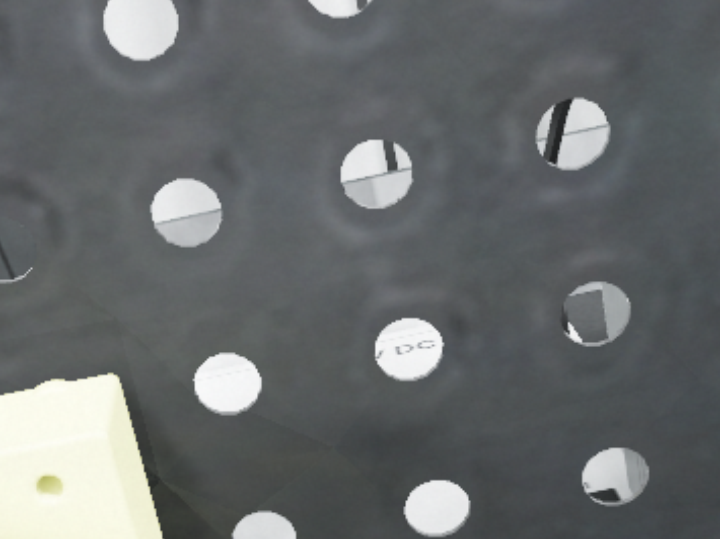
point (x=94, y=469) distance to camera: 12.0 cm
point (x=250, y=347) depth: 13.0 cm
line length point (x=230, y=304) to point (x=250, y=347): 0.4 cm
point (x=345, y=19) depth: 12.1 cm
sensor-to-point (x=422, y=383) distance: 13.2 cm
